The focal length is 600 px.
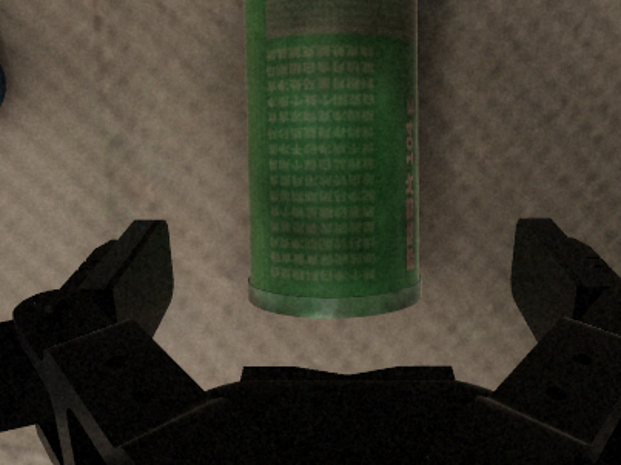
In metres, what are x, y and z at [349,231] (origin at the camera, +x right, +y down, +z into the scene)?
(0.013, -0.001, 0.194)

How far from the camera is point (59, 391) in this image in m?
0.08

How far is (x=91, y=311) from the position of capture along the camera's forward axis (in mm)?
103

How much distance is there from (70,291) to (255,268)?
0.354ft

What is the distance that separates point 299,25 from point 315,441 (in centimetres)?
14.4

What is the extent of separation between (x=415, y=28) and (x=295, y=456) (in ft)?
0.55

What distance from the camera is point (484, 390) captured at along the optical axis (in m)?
0.08

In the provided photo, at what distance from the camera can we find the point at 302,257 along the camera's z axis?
197mm

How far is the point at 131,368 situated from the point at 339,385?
28 mm

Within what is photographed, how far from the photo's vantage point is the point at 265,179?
7.96 inches

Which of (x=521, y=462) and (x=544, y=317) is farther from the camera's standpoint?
(x=544, y=317)

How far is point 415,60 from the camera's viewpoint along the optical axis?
0.20 metres

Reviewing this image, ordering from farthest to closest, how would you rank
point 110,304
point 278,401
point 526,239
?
point 526,239 > point 110,304 > point 278,401

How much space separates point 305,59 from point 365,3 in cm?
2.6

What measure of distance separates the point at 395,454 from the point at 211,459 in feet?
0.08

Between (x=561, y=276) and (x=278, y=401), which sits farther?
(x=561, y=276)

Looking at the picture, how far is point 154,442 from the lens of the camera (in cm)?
6.4

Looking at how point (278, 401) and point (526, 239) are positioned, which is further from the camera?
point (526, 239)

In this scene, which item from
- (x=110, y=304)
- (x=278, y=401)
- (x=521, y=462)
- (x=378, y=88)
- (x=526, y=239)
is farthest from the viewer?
(x=378, y=88)

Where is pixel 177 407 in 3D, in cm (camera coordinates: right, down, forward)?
(-1.5, 2.0, 7.3)

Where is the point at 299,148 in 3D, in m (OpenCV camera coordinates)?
(-0.003, -0.028, 0.192)

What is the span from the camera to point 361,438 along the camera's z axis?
2.97 inches

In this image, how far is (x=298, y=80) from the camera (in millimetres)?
189
